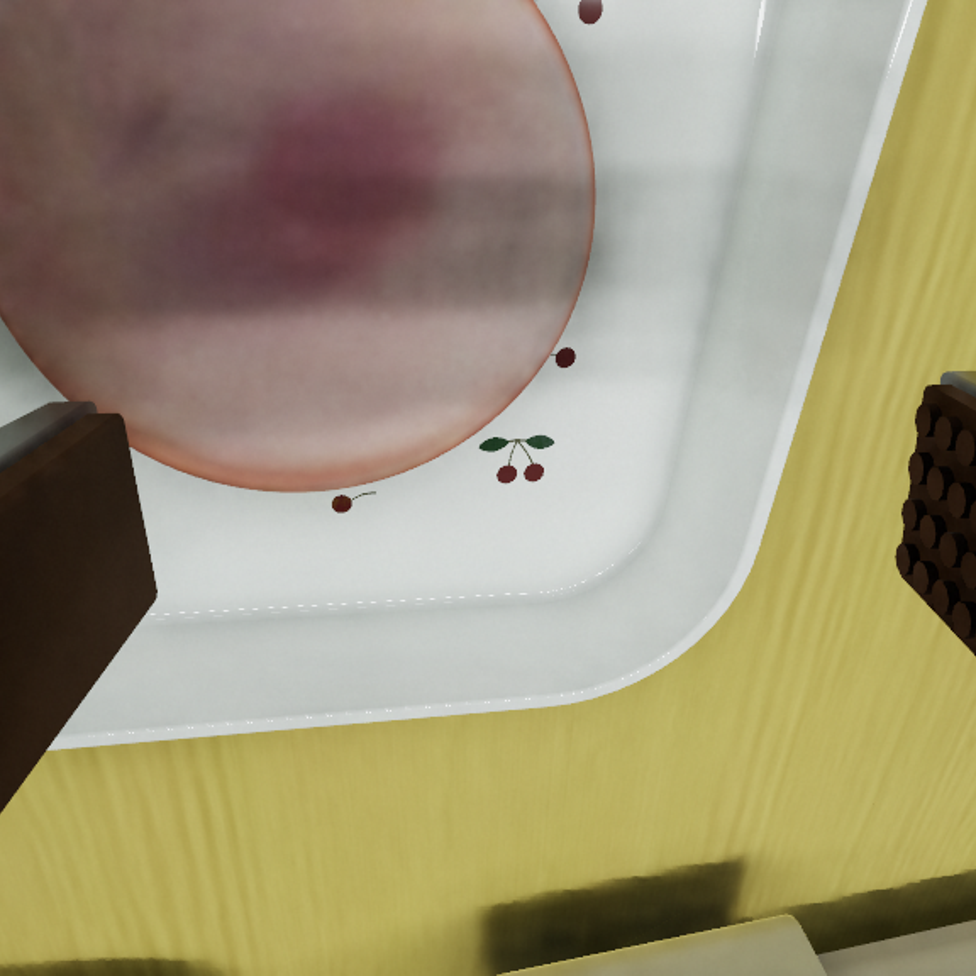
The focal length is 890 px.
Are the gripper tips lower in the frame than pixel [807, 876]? no
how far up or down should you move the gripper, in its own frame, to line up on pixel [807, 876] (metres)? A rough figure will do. down: 0.16 m
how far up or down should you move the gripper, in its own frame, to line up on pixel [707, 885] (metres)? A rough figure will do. down: 0.16 m
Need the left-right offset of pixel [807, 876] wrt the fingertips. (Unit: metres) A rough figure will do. right: 0.09 m
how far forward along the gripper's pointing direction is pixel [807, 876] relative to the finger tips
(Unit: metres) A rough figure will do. 0.10 m
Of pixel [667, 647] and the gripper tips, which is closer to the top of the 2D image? the gripper tips
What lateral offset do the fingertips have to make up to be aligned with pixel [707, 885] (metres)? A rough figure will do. right: 0.06 m
